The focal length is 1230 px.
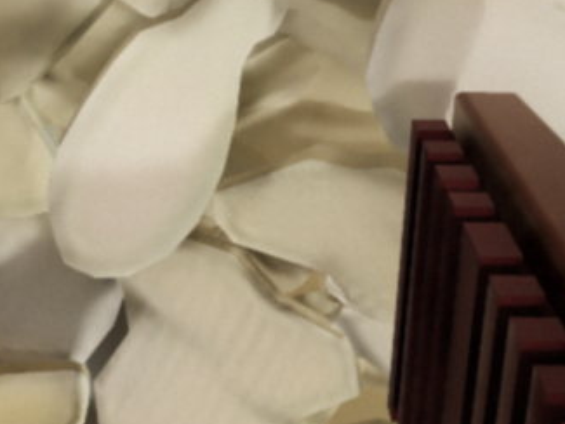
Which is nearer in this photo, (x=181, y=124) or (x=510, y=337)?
(x=510, y=337)

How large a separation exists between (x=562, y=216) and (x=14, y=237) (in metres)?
0.106

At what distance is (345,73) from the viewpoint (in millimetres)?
122

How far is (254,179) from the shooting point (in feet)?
0.426

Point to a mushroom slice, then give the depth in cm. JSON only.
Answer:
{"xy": [166, 164], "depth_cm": 11.6}

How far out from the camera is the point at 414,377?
0.072 meters

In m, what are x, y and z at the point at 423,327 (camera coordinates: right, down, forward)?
(0.008, 0.007, 0.070)

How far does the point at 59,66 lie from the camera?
13.7cm

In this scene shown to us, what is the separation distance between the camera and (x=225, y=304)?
14.8cm

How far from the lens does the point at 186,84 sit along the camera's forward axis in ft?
0.375

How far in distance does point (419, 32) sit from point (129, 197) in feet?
0.138

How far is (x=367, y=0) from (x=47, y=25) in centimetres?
3.3

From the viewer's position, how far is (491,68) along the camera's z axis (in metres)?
0.086

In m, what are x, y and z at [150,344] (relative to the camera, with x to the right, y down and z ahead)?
(-0.017, 0.017, 0.153)

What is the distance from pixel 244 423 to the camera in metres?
0.153

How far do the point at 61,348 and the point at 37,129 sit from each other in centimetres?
3.3
